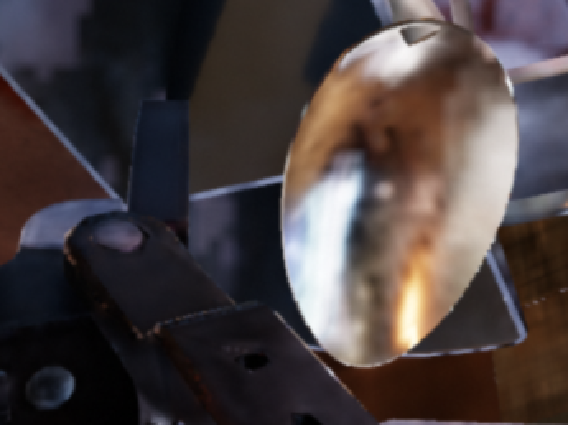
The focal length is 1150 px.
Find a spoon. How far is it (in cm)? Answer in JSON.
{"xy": [367, 277], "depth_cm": 19.1}
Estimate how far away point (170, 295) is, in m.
0.111
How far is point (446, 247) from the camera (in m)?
0.186
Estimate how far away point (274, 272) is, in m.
0.256
